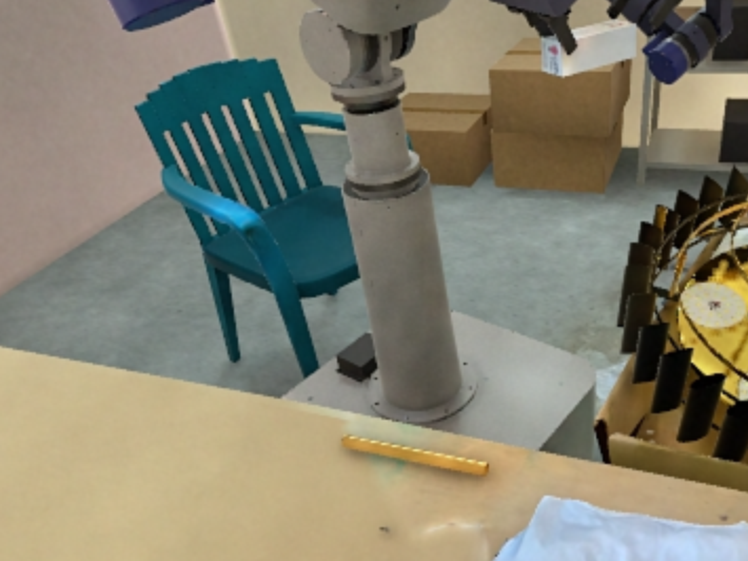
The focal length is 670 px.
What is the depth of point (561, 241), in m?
2.601
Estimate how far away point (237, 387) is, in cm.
206.0
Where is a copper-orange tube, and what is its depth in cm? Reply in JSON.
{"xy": [420, 456], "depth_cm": 63.8}
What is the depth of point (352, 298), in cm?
240.4
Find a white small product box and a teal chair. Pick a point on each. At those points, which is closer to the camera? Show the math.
White small product box: at (607, 47), depth ≈ 84.4 cm
Teal chair: at (293, 258), depth ≈ 177.5 cm
Depths: 84.4 < 177.5
Closer: white small product box
